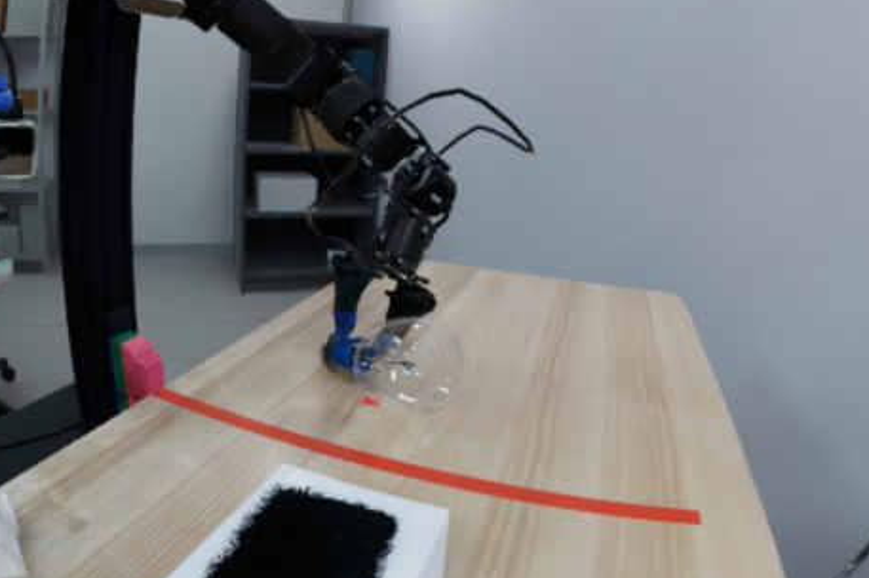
In camera coordinates, the white box at (419, 556) has a depth of 26.8 cm.
In camera coordinates, the black fur cloth at (295, 548) has a depth of 25.9 cm.
In camera coordinates, the clear glass container at (400, 366) has a depth of 51.2 cm.
The breadth of the clear glass container at (400, 366) is about 11.4 cm.
